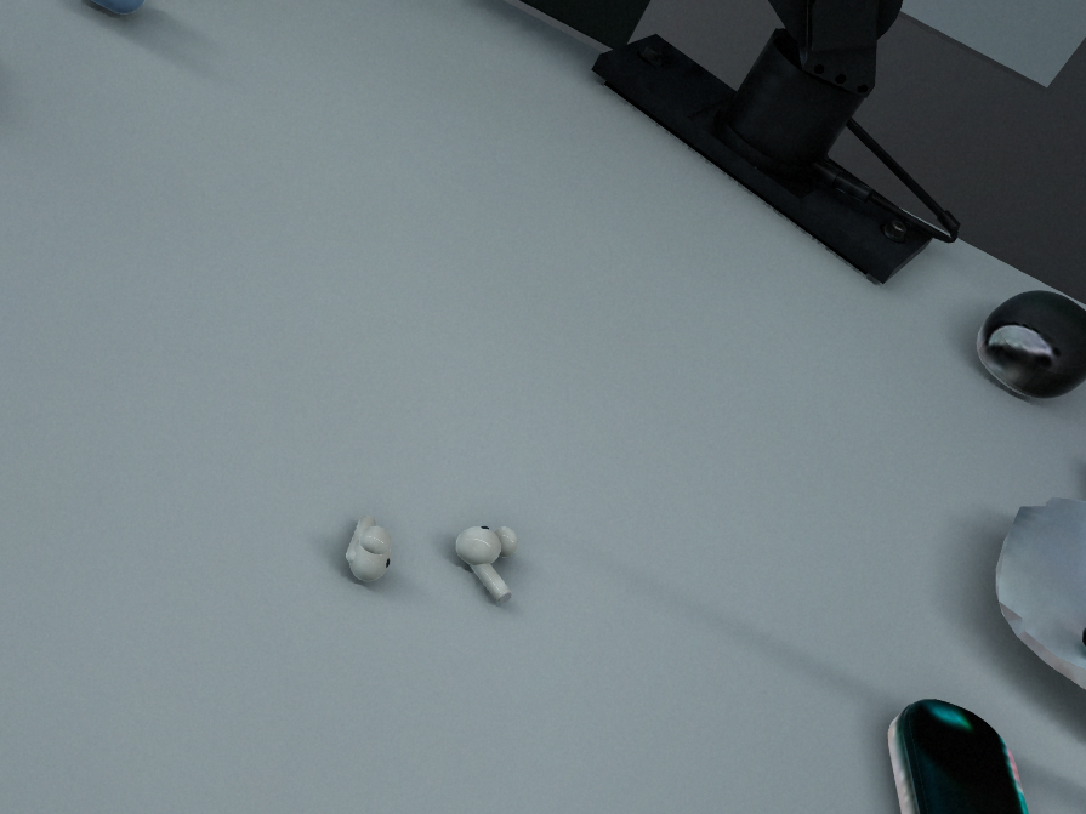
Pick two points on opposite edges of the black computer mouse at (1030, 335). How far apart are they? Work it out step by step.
Physical size ≈ 5.9 cm
Endpoints: (996, 308), (1085, 380)
Size in the image = √((1085 - 996)² + (380 - 308)²) = 114 px
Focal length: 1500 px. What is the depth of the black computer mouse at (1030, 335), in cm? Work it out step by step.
Depth = focal length × physical size / size in the image = 1500 × 5.9 / 114 = 77.6 cm
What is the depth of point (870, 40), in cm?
77.4
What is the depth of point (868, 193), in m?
0.833
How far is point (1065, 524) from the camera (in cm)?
66.1
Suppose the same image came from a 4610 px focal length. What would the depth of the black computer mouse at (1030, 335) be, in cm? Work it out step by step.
Depth = focal length × physical size / size in the image = 4610 × 5.9 / 114 = 238.6 cm
